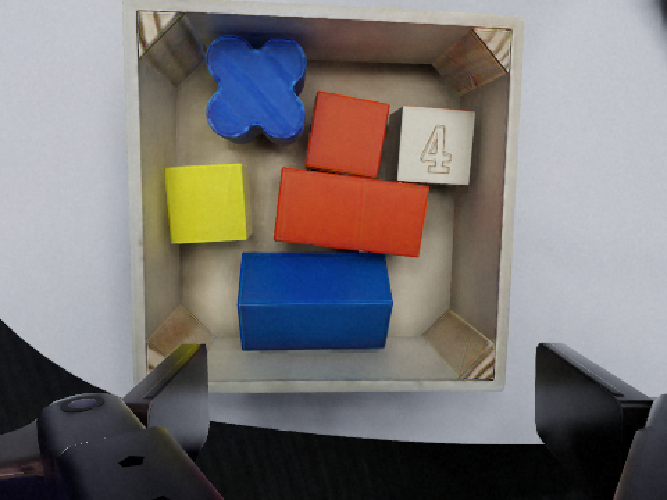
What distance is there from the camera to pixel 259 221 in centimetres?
24.2

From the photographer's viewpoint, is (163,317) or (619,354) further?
(619,354)

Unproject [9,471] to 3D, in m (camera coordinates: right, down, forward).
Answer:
(-0.042, 0.029, 0.073)

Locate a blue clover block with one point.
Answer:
(238, 68)

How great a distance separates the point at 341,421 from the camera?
26.1 centimetres

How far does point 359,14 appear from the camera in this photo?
0.589 feet

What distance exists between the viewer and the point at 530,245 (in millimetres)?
257

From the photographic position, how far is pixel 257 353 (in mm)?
224

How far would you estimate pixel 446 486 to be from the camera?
107.1 centimetres

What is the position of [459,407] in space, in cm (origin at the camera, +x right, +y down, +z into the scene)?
(6.0, 7.6, 26.5)

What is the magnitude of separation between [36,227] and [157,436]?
212mm

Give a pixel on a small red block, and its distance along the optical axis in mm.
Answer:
(338, 146), 212 mm

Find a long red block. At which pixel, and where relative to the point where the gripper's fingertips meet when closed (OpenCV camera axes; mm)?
(356, 204), offset (0, -48, 82)

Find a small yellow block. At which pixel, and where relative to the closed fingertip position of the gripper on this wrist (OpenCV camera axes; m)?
(192, 218), offset (-0.063, -0.043, 0.078)

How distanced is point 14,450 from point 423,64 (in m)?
0.211

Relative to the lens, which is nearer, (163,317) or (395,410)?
(163,317)

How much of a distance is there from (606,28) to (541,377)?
0.644ft

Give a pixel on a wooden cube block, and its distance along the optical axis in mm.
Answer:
(442, 154), 215 mm

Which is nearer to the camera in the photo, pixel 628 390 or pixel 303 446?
pixel 628 390

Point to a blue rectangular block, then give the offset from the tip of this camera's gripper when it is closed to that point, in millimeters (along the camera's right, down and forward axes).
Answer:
(274, 304), offset (-31, -10, 72)

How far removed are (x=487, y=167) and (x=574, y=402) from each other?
4.76 inches

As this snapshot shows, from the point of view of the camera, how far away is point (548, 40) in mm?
246

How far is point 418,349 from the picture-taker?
234 mm
